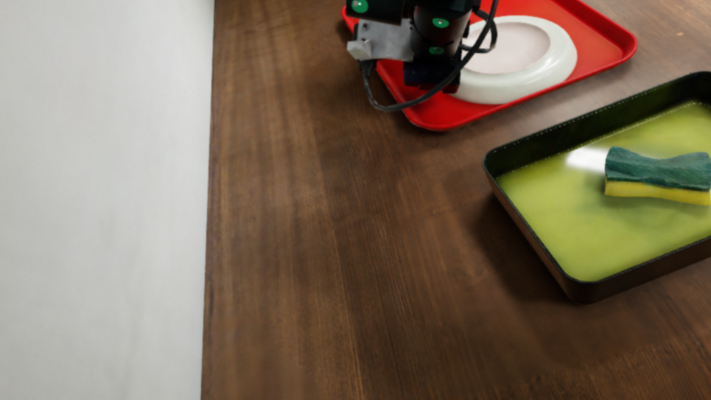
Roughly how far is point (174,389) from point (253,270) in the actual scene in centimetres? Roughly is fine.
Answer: 16 cm
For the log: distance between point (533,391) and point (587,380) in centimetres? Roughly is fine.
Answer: 4 cm
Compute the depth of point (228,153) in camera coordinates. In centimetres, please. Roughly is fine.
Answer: 75 cm
